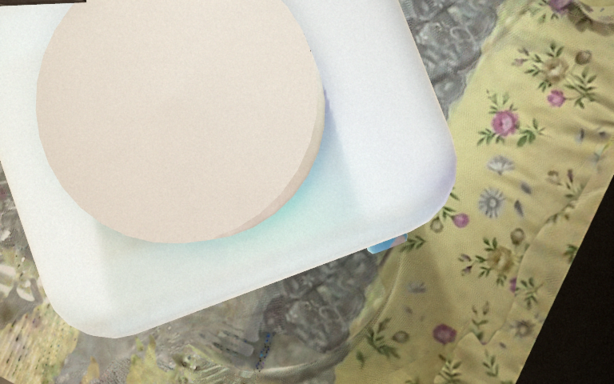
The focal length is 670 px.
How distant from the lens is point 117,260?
254 millimetres

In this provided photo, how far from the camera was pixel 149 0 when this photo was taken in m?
0.22

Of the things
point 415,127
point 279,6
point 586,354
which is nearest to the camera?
point 279,6

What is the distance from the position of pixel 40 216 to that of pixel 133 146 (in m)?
0.06

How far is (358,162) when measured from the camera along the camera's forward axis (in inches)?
9.68

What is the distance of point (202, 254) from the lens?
0.823ft

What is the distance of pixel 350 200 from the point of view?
246 millimetres

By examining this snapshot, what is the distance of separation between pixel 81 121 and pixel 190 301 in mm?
79

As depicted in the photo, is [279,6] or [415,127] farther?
[415,127]

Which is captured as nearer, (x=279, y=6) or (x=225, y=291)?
(x=279, y=6)

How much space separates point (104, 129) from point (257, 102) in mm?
52

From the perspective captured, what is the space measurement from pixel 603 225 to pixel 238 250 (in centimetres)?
91.2

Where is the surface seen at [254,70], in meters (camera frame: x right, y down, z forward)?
(-0.017, -0.040, 0.217)

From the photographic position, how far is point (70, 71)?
0.23 metres

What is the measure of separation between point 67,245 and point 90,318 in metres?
0.03

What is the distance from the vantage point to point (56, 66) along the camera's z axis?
0.740 ft

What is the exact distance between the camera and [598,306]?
1020 mm

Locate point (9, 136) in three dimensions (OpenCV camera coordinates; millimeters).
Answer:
(-116, -22, 262)

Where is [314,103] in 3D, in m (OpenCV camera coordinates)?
(0.002, -0.029, 0.216)

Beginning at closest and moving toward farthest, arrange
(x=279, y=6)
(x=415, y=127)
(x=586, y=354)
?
(x=279, y=6), (x=415, y=127), (x=586, y=354)

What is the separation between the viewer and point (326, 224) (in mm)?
246

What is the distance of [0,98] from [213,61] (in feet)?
0.33
